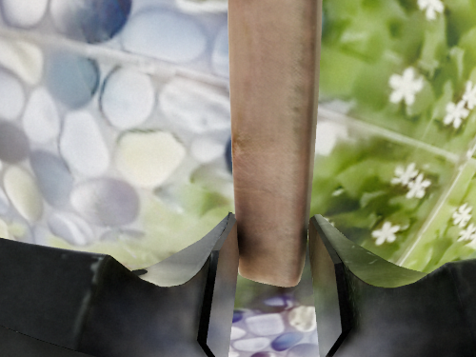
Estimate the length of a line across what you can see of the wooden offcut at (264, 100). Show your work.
Real span ~ 3.1 cm
Endpoints: (229, 100), (317, 100)
Apparent span = 317 - 229 = 88 px
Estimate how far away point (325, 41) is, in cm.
17.4
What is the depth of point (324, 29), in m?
0.17
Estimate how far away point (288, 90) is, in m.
0.10
